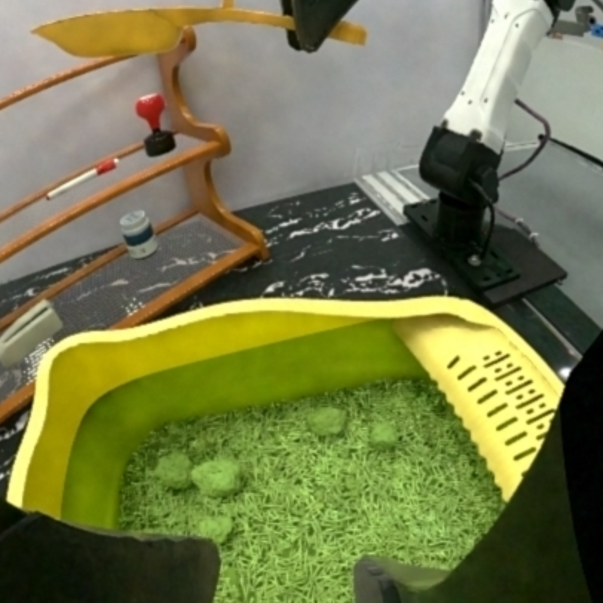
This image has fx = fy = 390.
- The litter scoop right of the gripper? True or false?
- false
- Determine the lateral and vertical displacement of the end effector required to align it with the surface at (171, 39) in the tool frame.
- The move is 94 mm to the left and 203 mm up.
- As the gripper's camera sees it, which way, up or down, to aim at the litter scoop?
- Needs to go up.
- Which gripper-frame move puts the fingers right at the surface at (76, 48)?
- It's 144 mm to the left, 193 mm up and 98 mm forward.
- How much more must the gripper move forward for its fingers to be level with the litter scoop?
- 106 mm along the approach axis.
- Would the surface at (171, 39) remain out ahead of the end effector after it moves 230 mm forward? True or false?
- false
